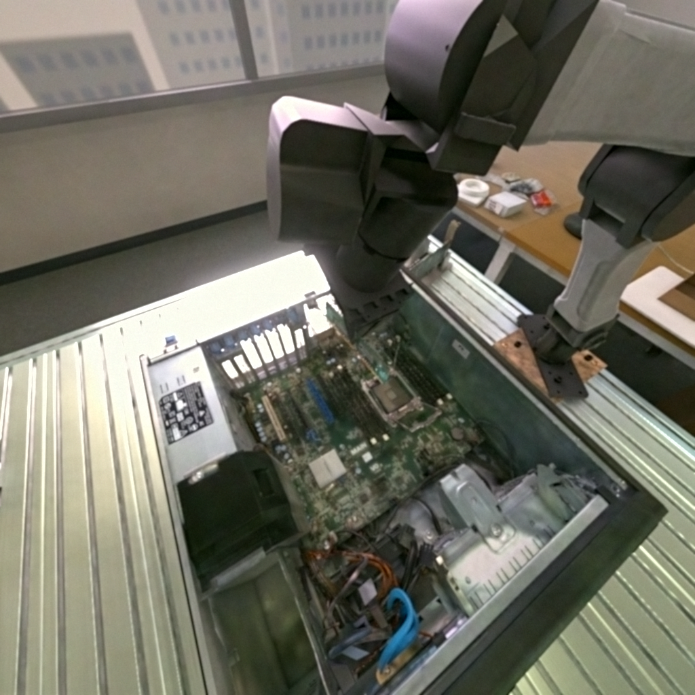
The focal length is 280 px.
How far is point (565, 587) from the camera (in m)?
0.235
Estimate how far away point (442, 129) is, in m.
0.138
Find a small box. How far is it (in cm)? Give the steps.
Pixel: (503, 201)
Endpoints: (490, 196), (519, 211)
Size in pixels = √((519 − 490)² + (211 − 196)²) = 33 px
True size ≈ 12.1 cm
Depth = focal length × true size ÷ size in pixels = 280 × 12.1 ÷ 33 = 102.7 cm
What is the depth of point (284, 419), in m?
0.474
